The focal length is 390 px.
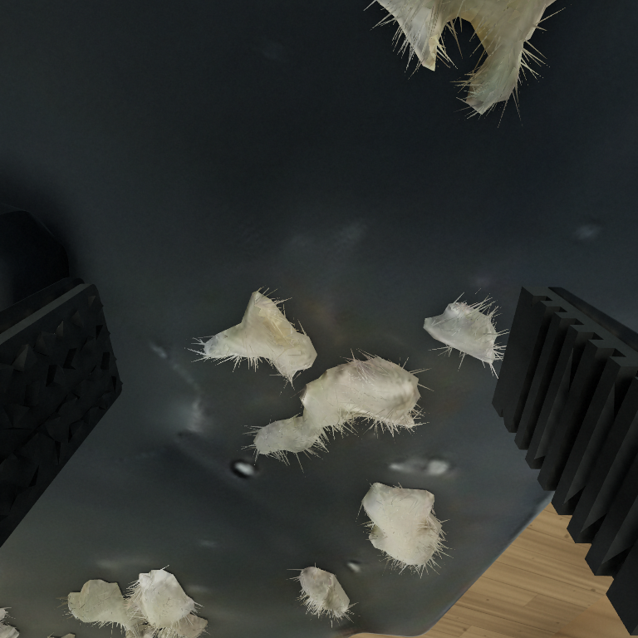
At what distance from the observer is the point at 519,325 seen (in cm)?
6.4

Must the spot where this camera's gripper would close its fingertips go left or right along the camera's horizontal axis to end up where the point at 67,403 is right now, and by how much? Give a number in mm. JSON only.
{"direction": "left", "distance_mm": 36}

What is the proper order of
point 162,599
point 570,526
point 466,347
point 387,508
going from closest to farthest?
point 570,526, point 466,347, point 387,508, point 162,599

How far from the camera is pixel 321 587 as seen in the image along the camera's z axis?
169 mm

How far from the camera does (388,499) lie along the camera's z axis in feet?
0.479

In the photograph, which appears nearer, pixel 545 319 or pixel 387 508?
pixel 545 319

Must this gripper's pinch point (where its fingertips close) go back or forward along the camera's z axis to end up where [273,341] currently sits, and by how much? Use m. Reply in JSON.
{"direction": "forward", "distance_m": 0.045}

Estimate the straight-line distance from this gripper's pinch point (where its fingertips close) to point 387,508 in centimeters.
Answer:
10.5

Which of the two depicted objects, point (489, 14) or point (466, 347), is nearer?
point (489, 14)

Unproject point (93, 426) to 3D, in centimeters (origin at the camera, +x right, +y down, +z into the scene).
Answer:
(-3.8, 1.8, 6.6)

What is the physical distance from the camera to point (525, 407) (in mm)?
62

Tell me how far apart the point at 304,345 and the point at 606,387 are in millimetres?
83

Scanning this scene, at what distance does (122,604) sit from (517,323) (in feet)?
0.721

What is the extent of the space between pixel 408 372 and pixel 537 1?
0.096 m

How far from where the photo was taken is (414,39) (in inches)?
3.33

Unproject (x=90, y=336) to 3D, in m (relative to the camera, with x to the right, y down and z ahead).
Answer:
(-0.038, 0.003, 0.064)

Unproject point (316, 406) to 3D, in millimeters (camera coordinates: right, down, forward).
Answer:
(-1, 28, 126)

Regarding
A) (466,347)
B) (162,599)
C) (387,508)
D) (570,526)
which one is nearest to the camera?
(570,526)

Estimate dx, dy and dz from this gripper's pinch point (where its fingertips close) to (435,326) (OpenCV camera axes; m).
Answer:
(0.036, -0.002, 0.046)

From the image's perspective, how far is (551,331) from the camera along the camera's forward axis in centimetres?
5.5

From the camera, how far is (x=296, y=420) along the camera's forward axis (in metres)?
0.134

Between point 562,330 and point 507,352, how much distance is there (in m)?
0.015

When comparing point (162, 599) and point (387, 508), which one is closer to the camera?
point (387, 508)

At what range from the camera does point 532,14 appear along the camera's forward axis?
0.082 meters

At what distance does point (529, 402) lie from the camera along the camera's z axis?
6.1cm

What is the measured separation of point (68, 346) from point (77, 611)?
19.2cm
